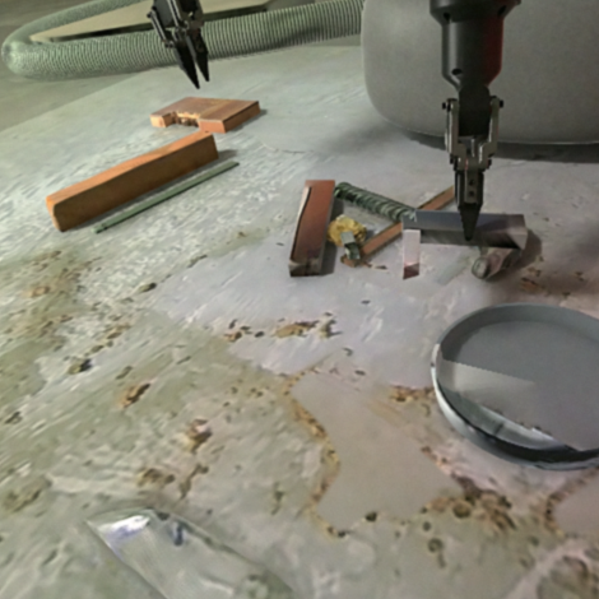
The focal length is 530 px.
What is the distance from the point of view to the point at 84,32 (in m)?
1.650

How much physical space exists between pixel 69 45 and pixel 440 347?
1.662 metres

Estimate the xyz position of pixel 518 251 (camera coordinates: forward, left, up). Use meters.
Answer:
(0.590, -0.246, 0.054)

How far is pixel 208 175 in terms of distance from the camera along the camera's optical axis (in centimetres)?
91.8

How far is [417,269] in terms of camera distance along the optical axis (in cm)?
45.3

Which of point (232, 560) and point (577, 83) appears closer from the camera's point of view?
point (232, 560)

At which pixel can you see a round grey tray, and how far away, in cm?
(523,405), 43.7 cm

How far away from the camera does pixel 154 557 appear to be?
37.5 centimetres

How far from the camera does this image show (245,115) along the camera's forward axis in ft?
3.690

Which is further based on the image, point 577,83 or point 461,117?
point 577,83

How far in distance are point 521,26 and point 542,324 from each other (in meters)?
0.397

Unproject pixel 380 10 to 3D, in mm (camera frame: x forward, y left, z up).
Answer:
(777, -120, 428)

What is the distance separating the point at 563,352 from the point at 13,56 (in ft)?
6.298

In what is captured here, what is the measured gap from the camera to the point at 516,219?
1.589 feet

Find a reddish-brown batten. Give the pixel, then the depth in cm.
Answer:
[311,214], 72.2 cm

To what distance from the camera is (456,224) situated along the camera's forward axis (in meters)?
0.486

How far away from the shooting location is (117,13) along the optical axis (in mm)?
1909

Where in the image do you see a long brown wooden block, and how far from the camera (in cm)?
[74,209], 83.2 cm

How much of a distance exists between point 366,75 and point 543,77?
0.298m

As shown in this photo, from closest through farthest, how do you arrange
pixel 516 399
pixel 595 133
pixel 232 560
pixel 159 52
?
pixel 232 560
pixel 516 399
pixel 595 133
pixel 159 52
